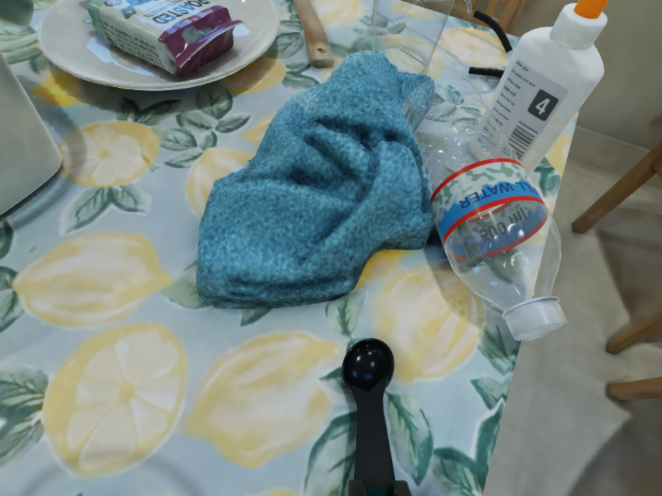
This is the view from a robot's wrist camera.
Is it the point at [275, 312] or the clear container at [410, 33] that's farther from the camera? Format: JSON Answer: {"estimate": "clear container at [410, 33]"}
Please verify whether the lens is less than 14 inches from the blue cloth at [313, 153]. Format: JSON Answer: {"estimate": true}
What distance separates the clear plastic bottle at [481, 242] from the camera? Give it in inches. Format: JSON Answer: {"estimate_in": 8.0}
The point at [347, 427] vs the point at [567, 335], which is nearer the lens? Format: JSON Answer: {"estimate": "point at [347, 427]"}
From this vantage point, how far off is the point at [322, 475]? Give it in inches. Format: JSON Answer: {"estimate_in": 7.3}
Range to the point at [335, 460]? Give it in inches. Format: JSON Answer: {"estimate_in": 7.5}
